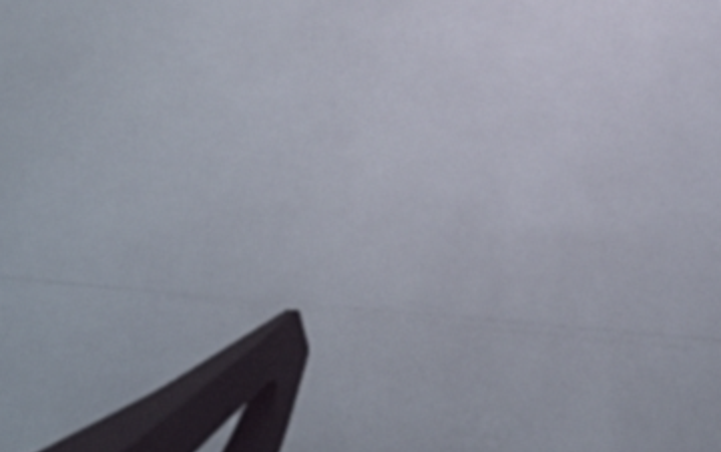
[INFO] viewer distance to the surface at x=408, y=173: 25.9 cm
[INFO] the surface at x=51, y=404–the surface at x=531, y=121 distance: 26.1 cm
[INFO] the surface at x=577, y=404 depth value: 20.2 cm
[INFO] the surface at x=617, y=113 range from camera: 25.3 cm
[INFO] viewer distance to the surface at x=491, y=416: 20.8 cm
